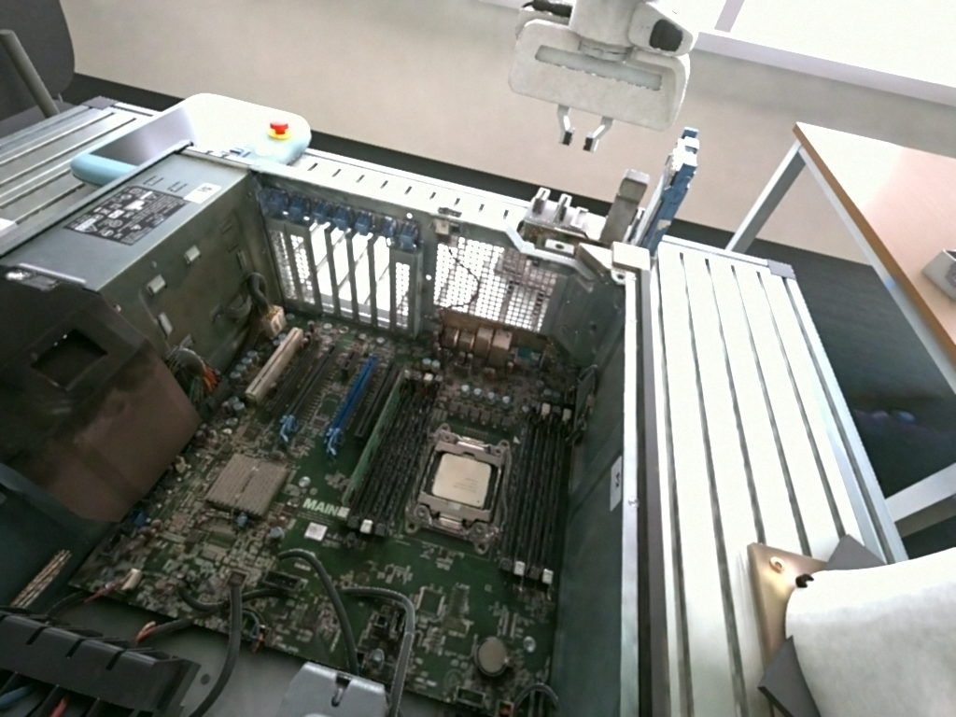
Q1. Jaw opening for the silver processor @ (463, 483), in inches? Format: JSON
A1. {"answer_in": 1.7}

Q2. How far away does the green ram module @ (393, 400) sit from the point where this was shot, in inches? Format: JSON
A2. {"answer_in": 15.6}

